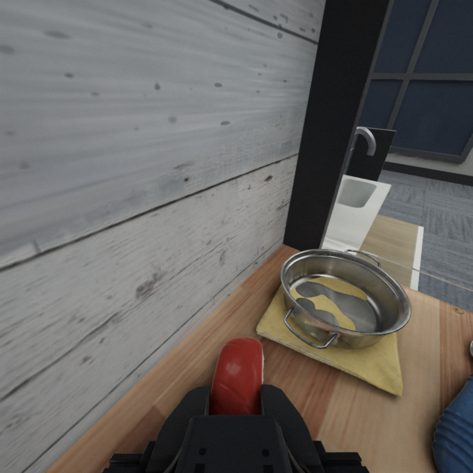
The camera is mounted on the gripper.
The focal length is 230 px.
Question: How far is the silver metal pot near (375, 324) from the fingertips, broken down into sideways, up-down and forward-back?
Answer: Right by 11.8 cm, then up by 2.7 cm, then forward by 6.0 cm.

